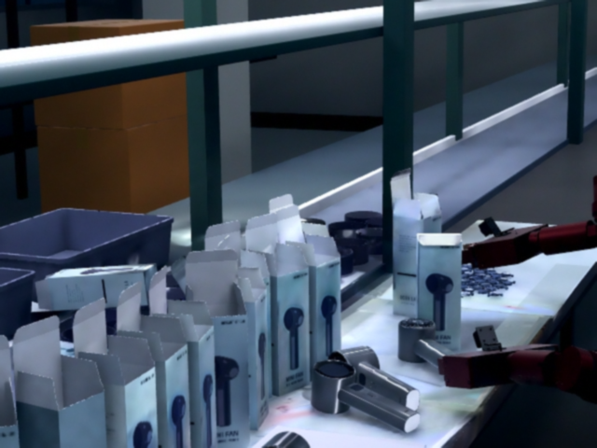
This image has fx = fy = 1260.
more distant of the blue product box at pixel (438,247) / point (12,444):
the blue product box at pixel (438,247)
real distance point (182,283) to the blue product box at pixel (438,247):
0.5 m
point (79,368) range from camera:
1.3 m
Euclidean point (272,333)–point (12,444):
0.6 m
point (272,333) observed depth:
1.8 m
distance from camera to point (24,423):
1.3 m
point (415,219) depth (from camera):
2.2 m
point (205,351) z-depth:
1.5 m
